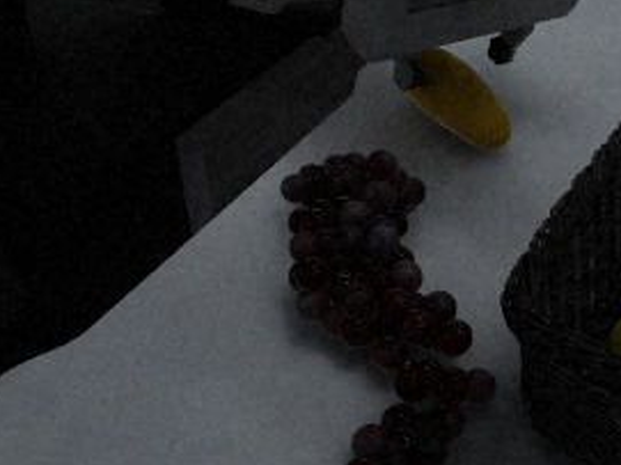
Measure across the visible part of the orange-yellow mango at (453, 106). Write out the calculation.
True span ≈ 4.8 cm
Endpoints: (437, 122), (482, 78)
Apparent span = √((482 - 437)² + (122 - 78)²) = 63 px
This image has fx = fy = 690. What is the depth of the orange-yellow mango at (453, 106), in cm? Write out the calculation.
Distance from the camera = focal length × true span / apparent span = 690 × 4.8 / 63 = 52.6 cm
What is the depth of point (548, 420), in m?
0.295
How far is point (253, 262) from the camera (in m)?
0.441
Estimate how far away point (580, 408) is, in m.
0.265
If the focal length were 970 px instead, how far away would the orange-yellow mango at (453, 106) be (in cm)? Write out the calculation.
Distance from the camera = focal length × true span / apparent span = 970 × 4.8 / 63 = 73.9 cm
